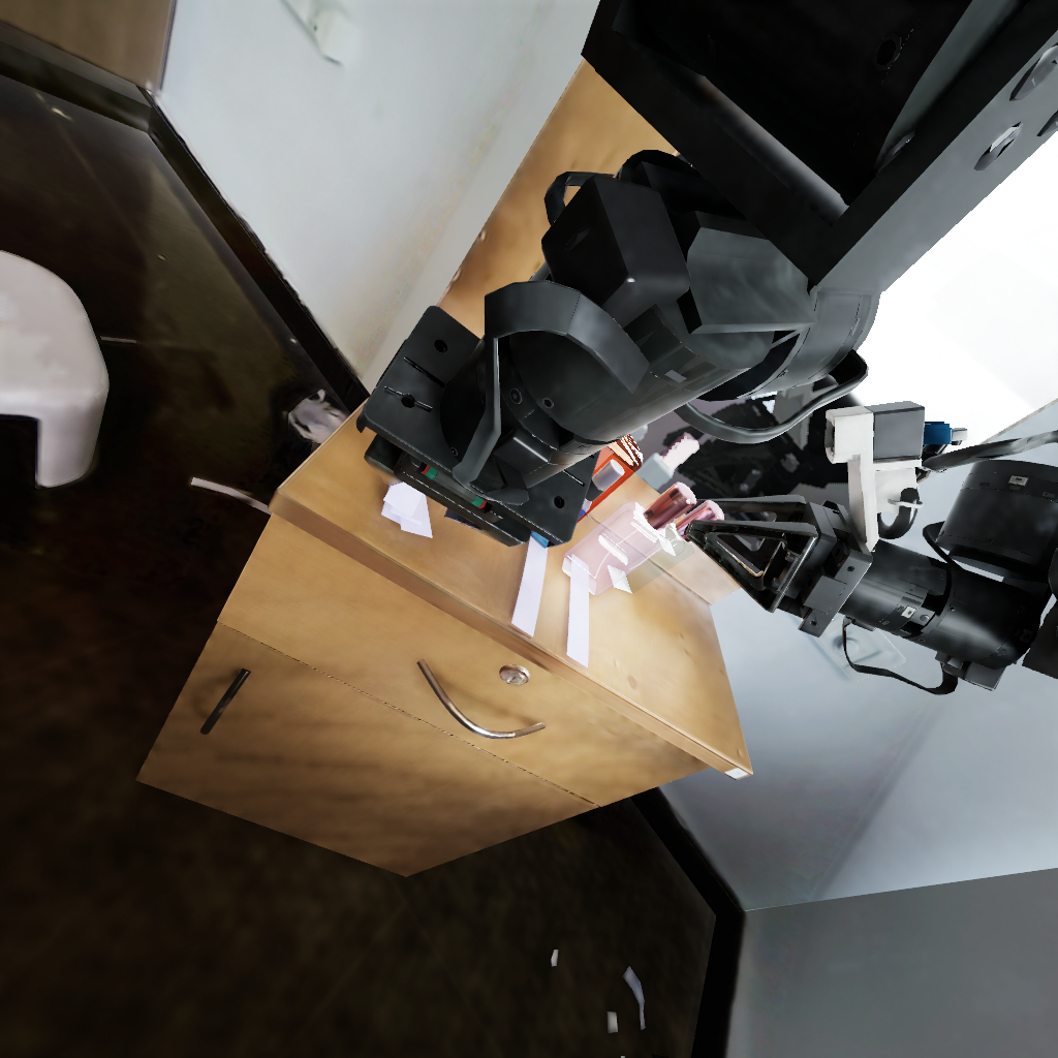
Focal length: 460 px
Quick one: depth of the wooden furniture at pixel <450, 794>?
Approx. 46.9 cm

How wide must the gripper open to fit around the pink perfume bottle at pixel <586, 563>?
Approx. 4.1 cm

